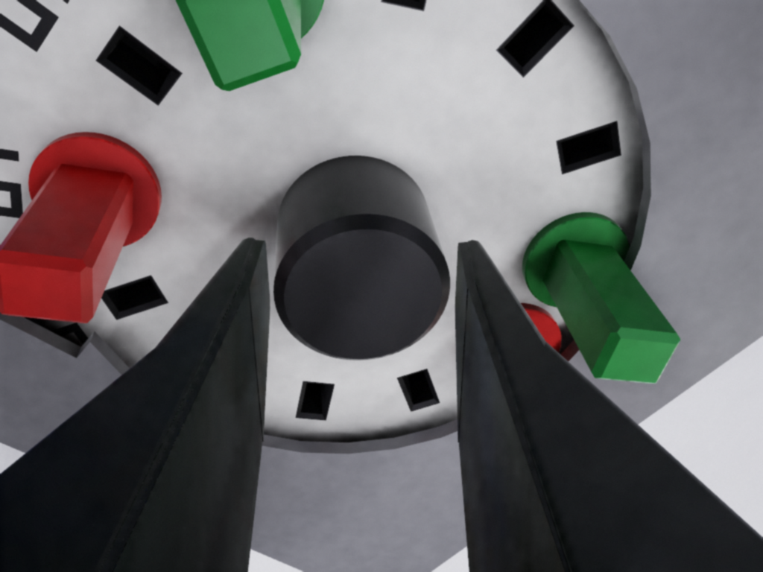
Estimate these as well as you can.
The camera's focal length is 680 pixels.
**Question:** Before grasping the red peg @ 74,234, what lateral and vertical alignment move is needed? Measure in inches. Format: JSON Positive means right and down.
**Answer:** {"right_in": -1.9, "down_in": -0.2}

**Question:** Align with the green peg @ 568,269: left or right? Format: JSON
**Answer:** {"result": "right"}

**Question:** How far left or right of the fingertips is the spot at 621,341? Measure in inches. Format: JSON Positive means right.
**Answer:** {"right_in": 1.9}

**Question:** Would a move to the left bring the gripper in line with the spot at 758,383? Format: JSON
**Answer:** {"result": false}

